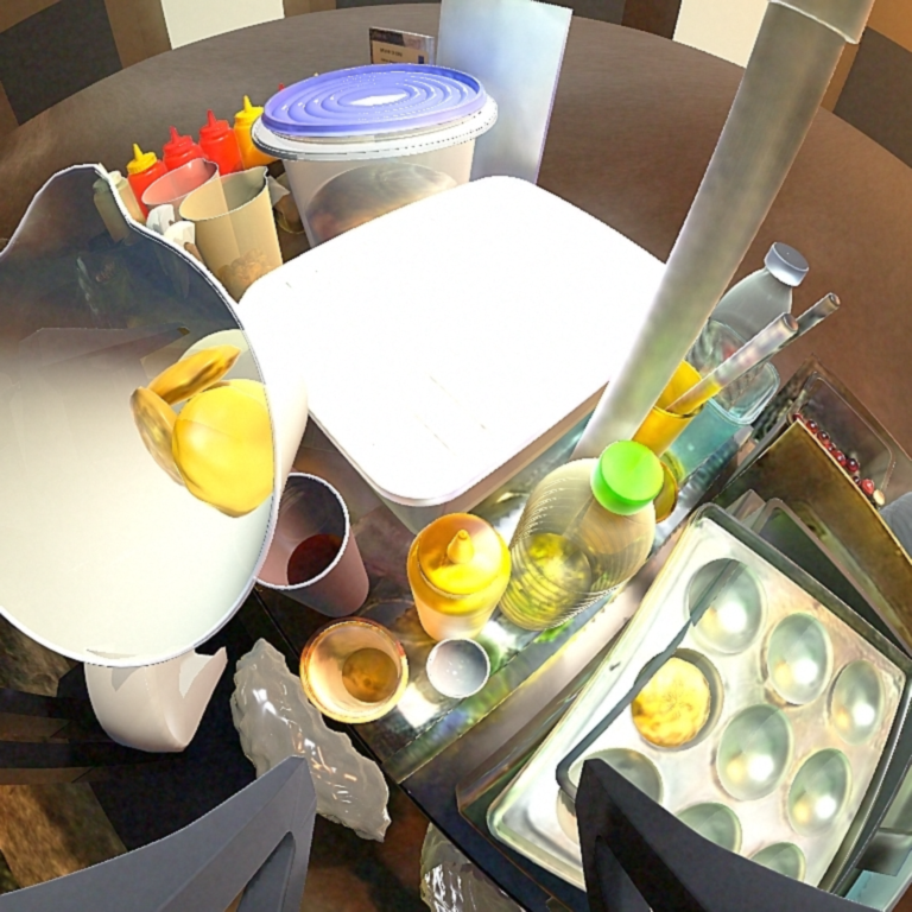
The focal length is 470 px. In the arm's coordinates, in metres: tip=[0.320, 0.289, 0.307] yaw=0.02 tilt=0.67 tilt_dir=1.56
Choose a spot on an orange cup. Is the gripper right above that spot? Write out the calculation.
Orange cup: at (360, 681)
Going straight down, the gripper lands at: (443, 717)
Error right in the image ≈ -0.067 m
Error up in the image ≈ 0.028 m
Image right, in the arm's axes = (cos(yaw), sin(yaw)) = (cos(0.02), sin(0.02)) = (1.000, 0.020)
Image up, in the arm's axes = (-sin(yaw), cos(yaw)) = (-0.020, 1.000)
Move = error right × image right + error up × image up = -0.067 × (1.000, 0.020) + 0.028 × (-0.020, 1.000) = (-0.068, 0.027) m
New position = tip + move = (0.320, 0.289) + (-0.068, 0.027) = (0.252, 0.316) m
Length of the move = √((-0.068)² + 0.027²) = 0.073 m
Lined up (within 0.02 m)? 0.073 ≥ 0.02, so no
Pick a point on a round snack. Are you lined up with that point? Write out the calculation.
Round snack: at (681, 709)
Going straight down, the gripper lands at: (443, 717)
Error right in the image ≈ 0.138 m
Error up in the image ≈ -0.001 m
Image right, in the arm's axes = (cos(yaw), sin(yaw)) = (cos(0.02), sin(0.02)) = (1.000, 0.020)
Image up, in the arm's axes = (-sin(yaw), cos(yaw)) = (-0.020, 1.000)
Move = error right × image right + error up × image up = 0.138 × (1.000, 0.020) + (-0.001) × (-0.020, 1.000) = (0.138, 0.002) m
New position = tip + move = (0.320, 0.289) + (0.138, 0.002) = (0.458, 0.291) m
Length of the move = √(0.138² + 0.002²) = 0.138 m
Lined up (within 0.02 m)? 0.138 ≥ 0.02, so no
